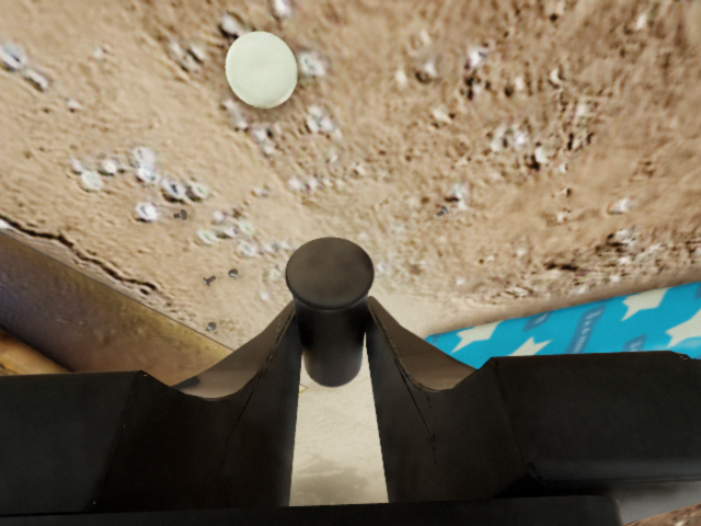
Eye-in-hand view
The dark cylinder @ (317, 274) lies at roughly 117 mm from the camera.
Between the spot at (296, 372) and the spot at (429, 355), the one closer to the camera is the spot at (429, 355).
The spot at (34, 457) appears at a camera distance of 32 mm.
By my estimate, the round pale green disk @ (268, 83) is 206 mm from the camera.
The 3D distance between the dark cylinder @ (317, 274) and the round pale green disk @ (268, 83) comes to 133 mm.
The direct distance between the spot at (269, 436) and the spot at (34, 457) works out to 64 mm.
A straight line from the spot at (460, 368) to the spot at (296, 372) would be 66 mm long.
Looking at the spot at (638, 329) and the spot at (433, 353), what sits nearer the lens is the spot at (433, 353).
